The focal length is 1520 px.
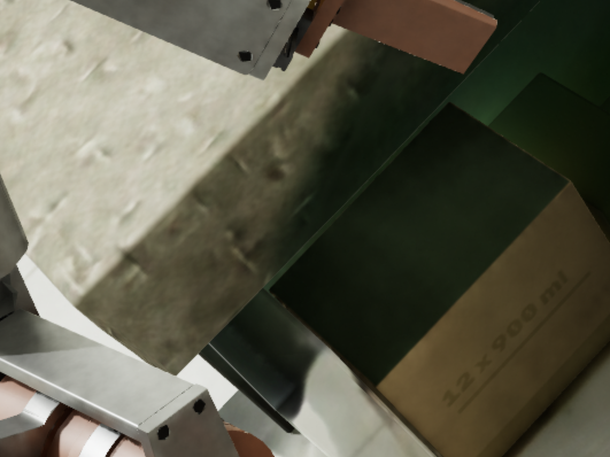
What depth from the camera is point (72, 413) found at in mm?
575

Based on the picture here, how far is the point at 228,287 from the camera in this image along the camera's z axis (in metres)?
1.076

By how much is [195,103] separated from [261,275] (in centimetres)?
13.2

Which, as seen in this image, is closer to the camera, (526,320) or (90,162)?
(90,162)

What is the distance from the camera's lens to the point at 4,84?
1.172 metres

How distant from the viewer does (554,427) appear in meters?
1.664

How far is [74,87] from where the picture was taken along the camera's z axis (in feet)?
3.700

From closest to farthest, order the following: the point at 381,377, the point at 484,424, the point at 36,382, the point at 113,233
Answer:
1. the point at 36,382
2. the point at 113,233
3. the point at 381,377
4. the point at 484,424

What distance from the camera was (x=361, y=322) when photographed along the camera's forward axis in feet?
5.072

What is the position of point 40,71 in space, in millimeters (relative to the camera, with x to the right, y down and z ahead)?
(-199, -118, 1158)

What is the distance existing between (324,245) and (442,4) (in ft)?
3.506

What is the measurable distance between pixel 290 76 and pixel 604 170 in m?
0.644

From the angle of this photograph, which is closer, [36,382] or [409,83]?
[36,382]

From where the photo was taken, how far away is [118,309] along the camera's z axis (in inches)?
40.40

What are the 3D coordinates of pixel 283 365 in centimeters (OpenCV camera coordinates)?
(-2.1, 12.9, 143.3)

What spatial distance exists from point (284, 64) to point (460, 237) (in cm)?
101.6

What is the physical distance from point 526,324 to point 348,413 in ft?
0.768

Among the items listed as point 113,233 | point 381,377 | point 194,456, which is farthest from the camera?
point 381,377

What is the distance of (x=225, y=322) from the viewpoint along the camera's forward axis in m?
1.092

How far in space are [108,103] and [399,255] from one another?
540 millimetres

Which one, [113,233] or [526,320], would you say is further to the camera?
[526,320]

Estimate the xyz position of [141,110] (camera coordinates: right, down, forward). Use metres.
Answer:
(-0.115, -0.083, 1.077)

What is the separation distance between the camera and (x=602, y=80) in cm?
185.5
